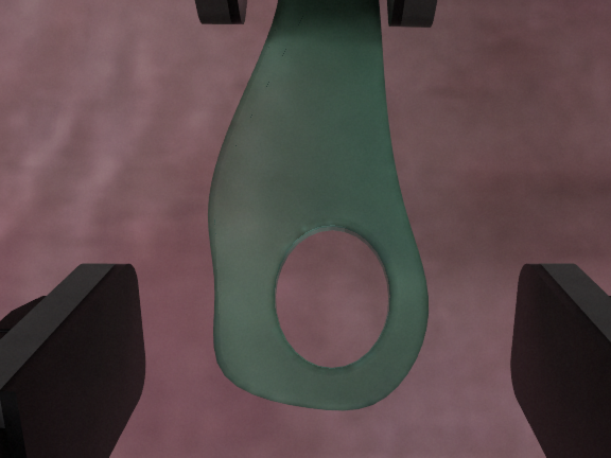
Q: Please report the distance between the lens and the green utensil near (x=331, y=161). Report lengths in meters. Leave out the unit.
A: 0.103
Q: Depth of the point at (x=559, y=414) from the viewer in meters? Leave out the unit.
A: 0.079
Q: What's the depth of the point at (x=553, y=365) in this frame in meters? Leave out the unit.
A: 0.081
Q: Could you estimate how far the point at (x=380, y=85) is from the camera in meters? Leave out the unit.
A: 0.105
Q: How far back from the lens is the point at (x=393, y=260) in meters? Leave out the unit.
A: 0.099
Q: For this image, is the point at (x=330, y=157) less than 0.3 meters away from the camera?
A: yes
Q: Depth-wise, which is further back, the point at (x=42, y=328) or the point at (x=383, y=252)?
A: point at (x=383, y=252)
